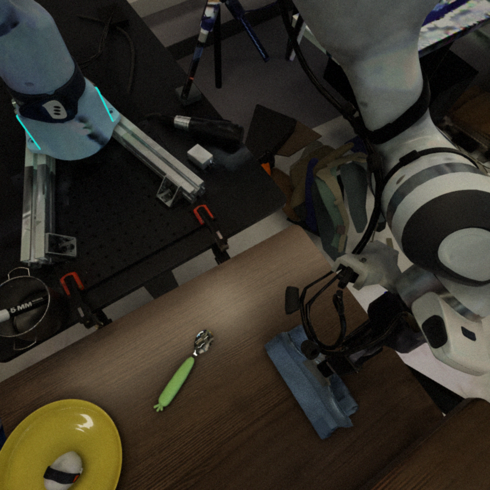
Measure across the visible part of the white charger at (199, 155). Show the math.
Physical size ≈ 5.2 cm
Endpoints: (190, 149), (210, 164)
Apparent size = √((210 - 190)² + (164 - 149)²) = 25 px
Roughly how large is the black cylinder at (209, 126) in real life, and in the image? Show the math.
Physical size ≈ 19.7 cm
Endpoints: (161, 115), (243, 135)
Apparent size = √((243 - 161)² + (135 - 115)²) = 84 px
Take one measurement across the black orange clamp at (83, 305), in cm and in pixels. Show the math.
Physical size ≈ 11.3 cm
Endpoints: (62, 277), (100, 328)
Apparent size = √((100 - 62)² + (328 - 277)²) = 64 px
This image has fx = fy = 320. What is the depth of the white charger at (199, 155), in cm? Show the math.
Distance from the camera = focal length × physical size / apparent size = 320 × 5.2 / 25 = 66.6 cm
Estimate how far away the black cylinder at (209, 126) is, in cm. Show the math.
Distance from the camera = focal length × physical size / apparent size = 320 × 19.7 / 84 = 75.0 cm
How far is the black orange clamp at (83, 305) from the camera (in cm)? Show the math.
Distance from the camera = focal length × physical size / apparent size = 320 × 11.3 / 64 = 56.5 cm
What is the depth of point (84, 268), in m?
0.585
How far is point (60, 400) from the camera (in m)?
0.534
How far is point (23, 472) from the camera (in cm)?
48.8
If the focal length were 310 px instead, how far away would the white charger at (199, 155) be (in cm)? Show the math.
Distance from the camera = focal length × physical size / apparent size = 310 × 5.2 / 25 = 64.5 cm
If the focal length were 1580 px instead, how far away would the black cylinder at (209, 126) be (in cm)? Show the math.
Distance from the camera = focal length × physical size / apparent size = 1580 × 19.7 / 84 = 370.5 cm
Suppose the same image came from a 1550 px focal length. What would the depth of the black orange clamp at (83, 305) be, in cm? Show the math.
Distance from the camera = focal length × physical size / apparent size = 1550 × 11.3 / 64 = 273.7 cm
